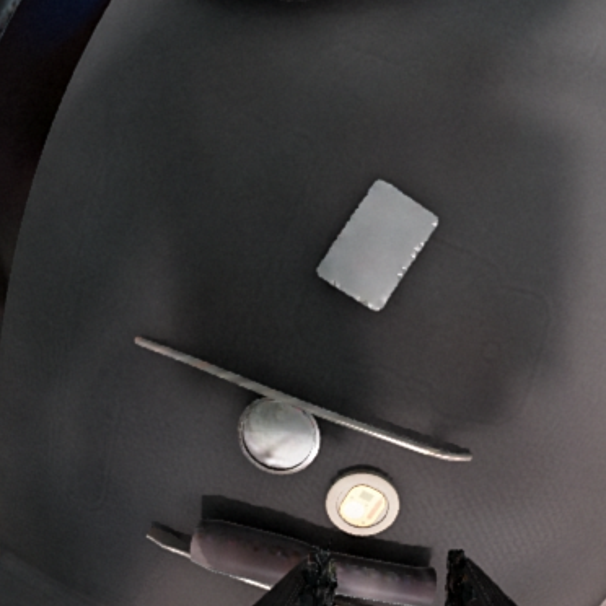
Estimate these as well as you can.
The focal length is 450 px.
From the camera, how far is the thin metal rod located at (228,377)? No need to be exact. 5 inches
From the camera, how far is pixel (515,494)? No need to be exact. 5 inches
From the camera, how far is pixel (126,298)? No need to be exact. 5 inches
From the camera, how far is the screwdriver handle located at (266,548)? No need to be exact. 5 inches
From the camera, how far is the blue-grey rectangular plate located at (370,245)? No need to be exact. 5 inches
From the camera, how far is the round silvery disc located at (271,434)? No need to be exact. 5 inches
